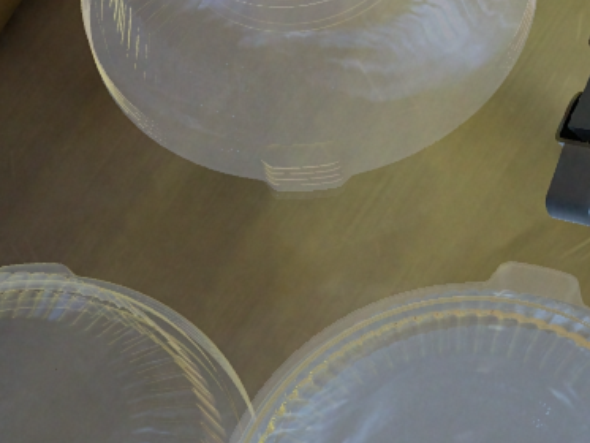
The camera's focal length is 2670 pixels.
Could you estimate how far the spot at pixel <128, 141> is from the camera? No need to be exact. 1.4 metres
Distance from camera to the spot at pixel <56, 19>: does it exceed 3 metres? nope
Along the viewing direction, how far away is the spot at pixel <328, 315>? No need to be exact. 1.3 metres
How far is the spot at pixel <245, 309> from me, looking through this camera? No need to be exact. 1.3 metres
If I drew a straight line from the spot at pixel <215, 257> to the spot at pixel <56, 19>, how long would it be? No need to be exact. 0.2 metres
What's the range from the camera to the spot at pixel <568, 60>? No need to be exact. 1.4 metres
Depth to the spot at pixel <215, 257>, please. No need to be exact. 1.4 metres
